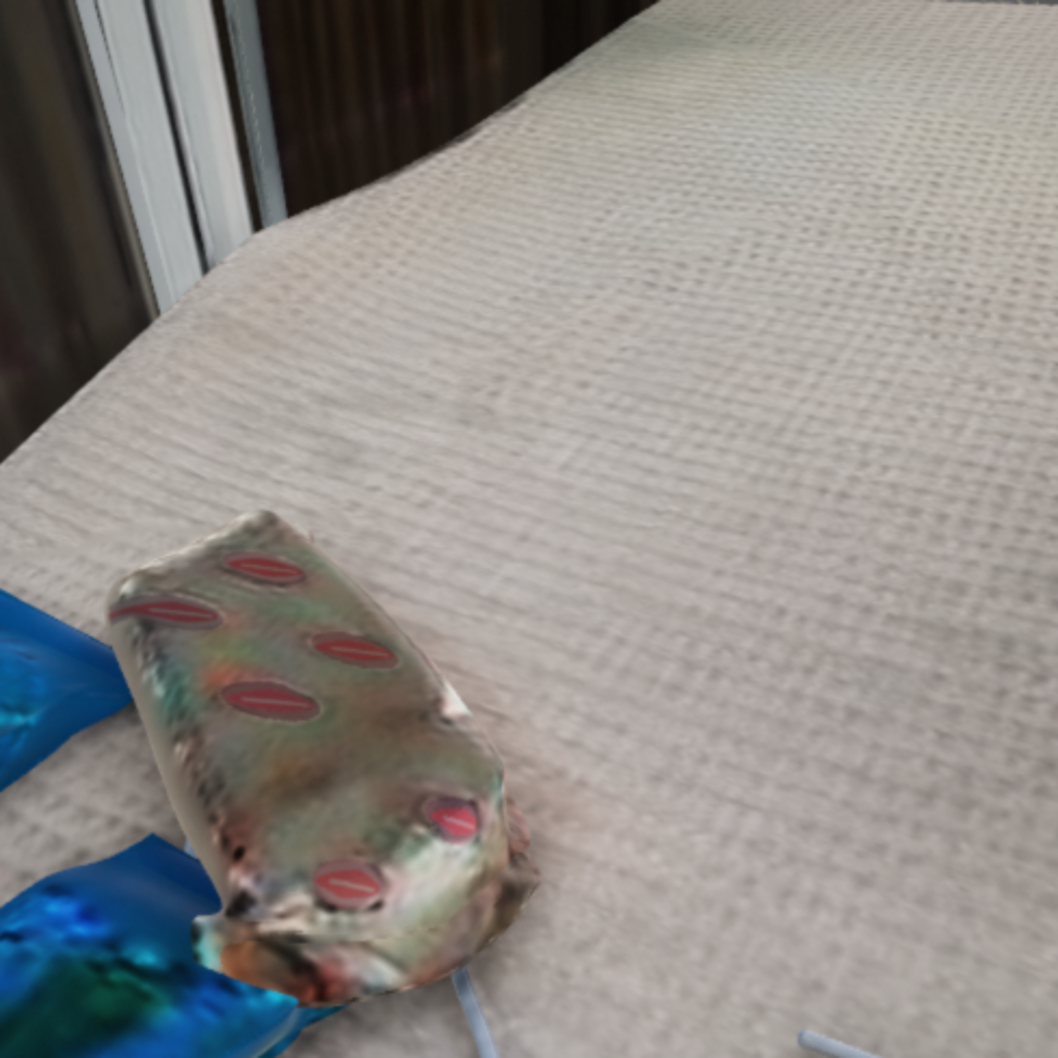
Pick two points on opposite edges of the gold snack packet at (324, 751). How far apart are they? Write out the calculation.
True size ≈ 7.6 cm
Edge pixels: (169, 796), (469, 710)
Size in pixels = √((469 − 169)² + (796 − 710)²) = 312 px
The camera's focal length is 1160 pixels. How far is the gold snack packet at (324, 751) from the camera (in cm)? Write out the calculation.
Distance = focal length × true size ÷ size in pixels = 1160 × 7.6 ÷ 312 = 28.3 cm
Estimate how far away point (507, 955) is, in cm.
27.0
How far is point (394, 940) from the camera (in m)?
0.255
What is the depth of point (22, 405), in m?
0.588
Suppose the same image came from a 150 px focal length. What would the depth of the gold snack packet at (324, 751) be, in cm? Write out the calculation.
Distance = focal length × true size ÷ size in pixels = 150 × 7.6 ÷ 312 = 3.7 cm
